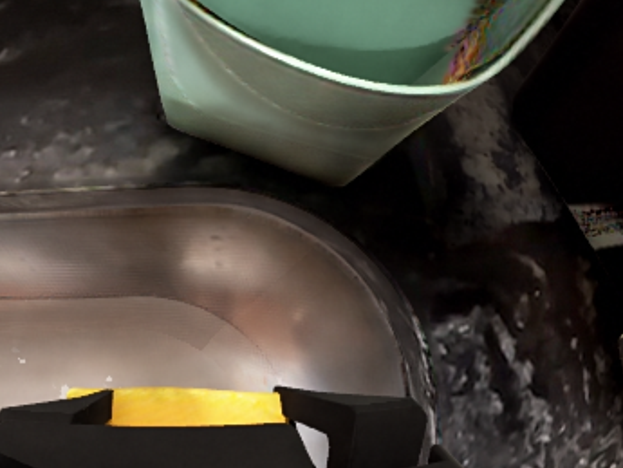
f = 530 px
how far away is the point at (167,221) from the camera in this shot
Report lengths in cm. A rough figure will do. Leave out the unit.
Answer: 20
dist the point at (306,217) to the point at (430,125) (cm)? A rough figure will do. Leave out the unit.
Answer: 7
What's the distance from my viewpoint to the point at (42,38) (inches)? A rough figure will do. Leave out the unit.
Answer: 7
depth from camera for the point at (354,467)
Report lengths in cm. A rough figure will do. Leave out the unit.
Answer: 12
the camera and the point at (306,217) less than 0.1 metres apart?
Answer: No.
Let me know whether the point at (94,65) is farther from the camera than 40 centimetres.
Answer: No.
